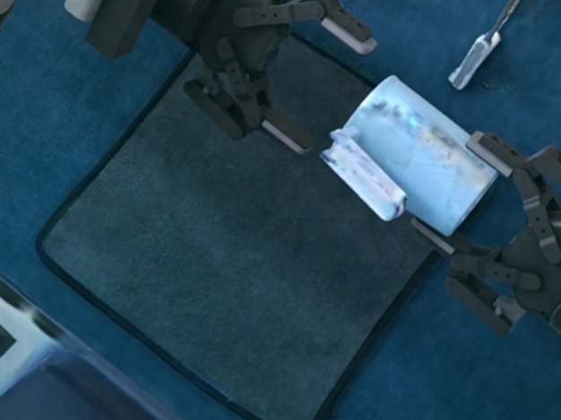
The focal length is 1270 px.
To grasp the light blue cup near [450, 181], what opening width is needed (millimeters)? 105
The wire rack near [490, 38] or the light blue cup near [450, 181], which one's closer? light blue cup
